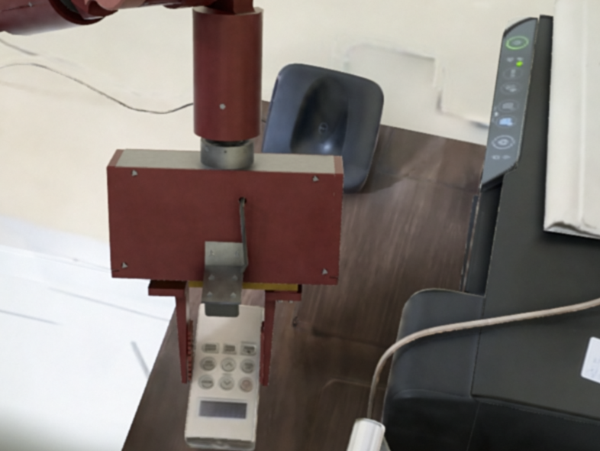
Calculate the distance from pixel 219,385 to the beige cable seen at 433,331.
Answer:
The distance from pixel 219,385 to the beige cable seen at 433,331 is 0.175 m.
Depth to the beige cable seen at 433,331, please.
Answer:
Seen from the camera, the beige cable seen at 433,331 lies at a depth of 0.730 m.
Is the camera more than 1 m away from pixel 219,385?
Answer:
No.
Pixel 426,394 is how far from the camera?
Answer:
From the viewpoint of this photo, pixel 426,394 is 0.721 m away.
Tell me how far into the scene pixel 236,148 sits, measured from the camera.
Answer:
Pixel 236,148 has a depth from the camera of 0.732 m.
